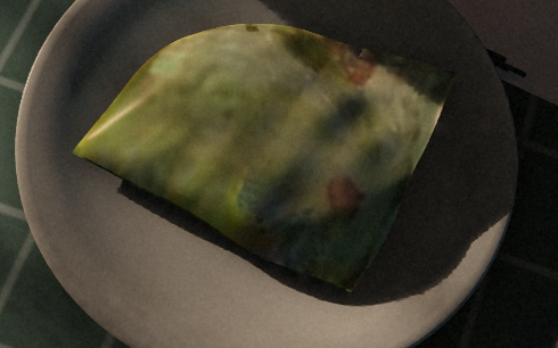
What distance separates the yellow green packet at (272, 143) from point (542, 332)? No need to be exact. approx. 12 centimetres
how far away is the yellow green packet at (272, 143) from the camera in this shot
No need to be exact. approx. 31 centimetres
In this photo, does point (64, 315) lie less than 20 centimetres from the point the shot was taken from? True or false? false
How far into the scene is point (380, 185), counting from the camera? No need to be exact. approx. 31 centimetres
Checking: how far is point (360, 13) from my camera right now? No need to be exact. approx. 36 centimetres
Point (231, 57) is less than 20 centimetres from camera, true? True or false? false
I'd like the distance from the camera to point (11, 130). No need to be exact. approx. 33 centimetres
